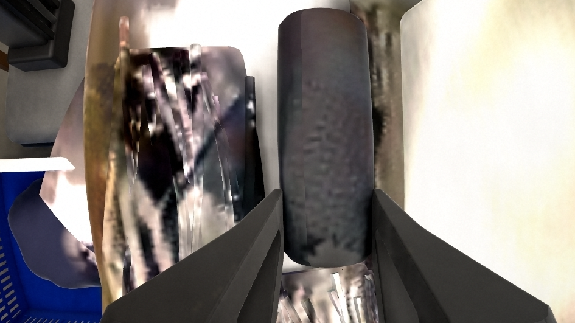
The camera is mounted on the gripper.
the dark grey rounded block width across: 3.3 centimetres.
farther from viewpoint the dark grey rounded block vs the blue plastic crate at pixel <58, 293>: The blue plastic crate.
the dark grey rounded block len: 8.5 centimetres.
